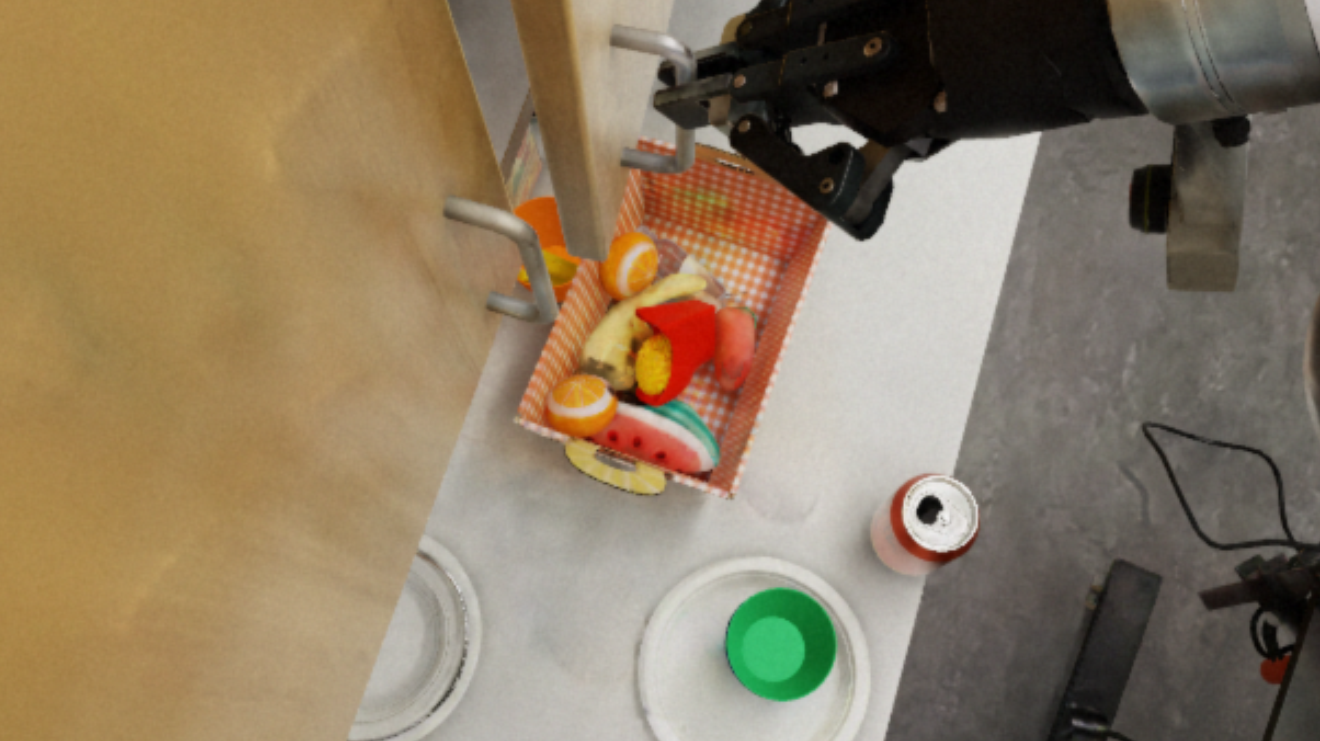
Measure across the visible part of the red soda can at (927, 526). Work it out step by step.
True size: about 6.4 cm
Edge pixels: (893, 493), (958, 557)
Size in pixels = sqrt((958 - 893)^2 + (557 - 493)^2) = 91 px
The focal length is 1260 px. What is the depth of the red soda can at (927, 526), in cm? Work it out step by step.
Distance from the camera = focal length * true size / size in pixels = 1260 * 6.4 / 91 = 88.6 cm
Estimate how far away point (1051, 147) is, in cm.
206.0
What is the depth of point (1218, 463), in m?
1.907
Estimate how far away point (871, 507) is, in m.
1.031
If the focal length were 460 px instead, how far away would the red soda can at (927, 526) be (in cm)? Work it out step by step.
Distance from the camera = focal length * true size / size in pixels = 460 * 6.4 / 91 = 32.4 cm
